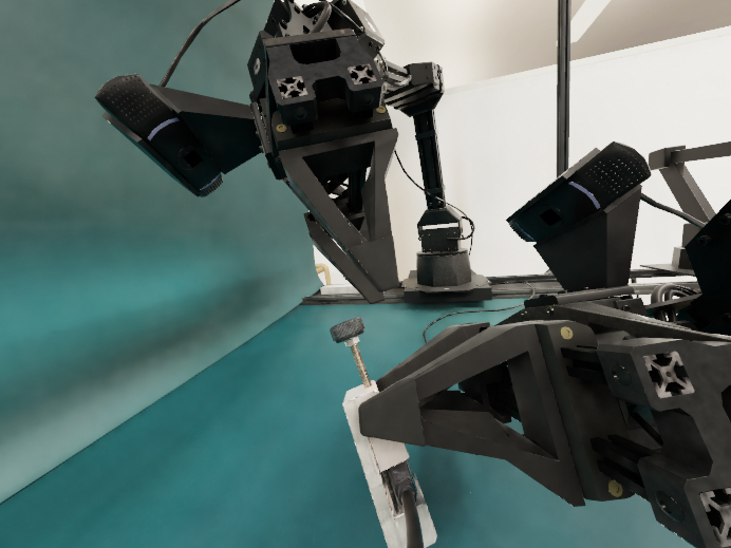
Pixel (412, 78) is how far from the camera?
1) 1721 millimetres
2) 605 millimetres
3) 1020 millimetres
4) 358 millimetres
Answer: 4
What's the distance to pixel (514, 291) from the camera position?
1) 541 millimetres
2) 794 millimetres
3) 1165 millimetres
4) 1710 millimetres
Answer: 1
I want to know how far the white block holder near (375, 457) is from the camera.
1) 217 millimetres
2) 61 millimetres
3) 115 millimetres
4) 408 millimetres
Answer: 3
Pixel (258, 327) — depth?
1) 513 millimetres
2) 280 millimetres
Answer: 1
